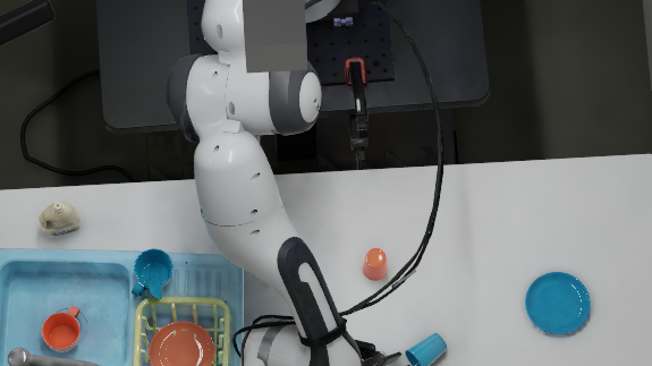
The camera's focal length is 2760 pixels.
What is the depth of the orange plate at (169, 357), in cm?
409.8
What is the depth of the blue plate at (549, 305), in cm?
420.4
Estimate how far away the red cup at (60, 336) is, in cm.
424.1
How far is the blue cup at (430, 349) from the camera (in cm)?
441.6
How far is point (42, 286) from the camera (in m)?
4.174
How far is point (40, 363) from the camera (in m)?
3.887
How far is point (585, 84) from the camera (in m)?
5.007
